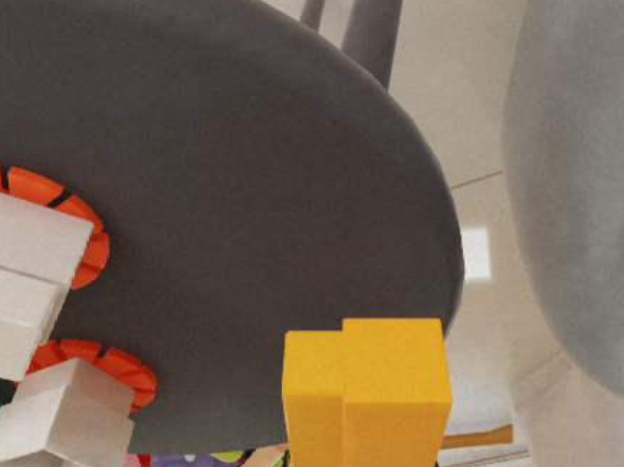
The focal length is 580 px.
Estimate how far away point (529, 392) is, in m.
0.93
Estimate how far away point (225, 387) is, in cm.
14.2
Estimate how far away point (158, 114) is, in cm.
8.6
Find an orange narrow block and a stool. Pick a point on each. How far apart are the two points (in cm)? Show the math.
Orange narrow block: pixel (384, 414), depth ≈ 7.6 cm
Stool: pixel (210, 191), depth ≈ 9.7 cm
Gap across the image ≈ 4.0 cm
Depth gap = 9.7 − 7.6 = 2.1 cm
Distance = √(gap across the image² + depth gap²) = √(4.0² + 2.1²) = 4.5 cm
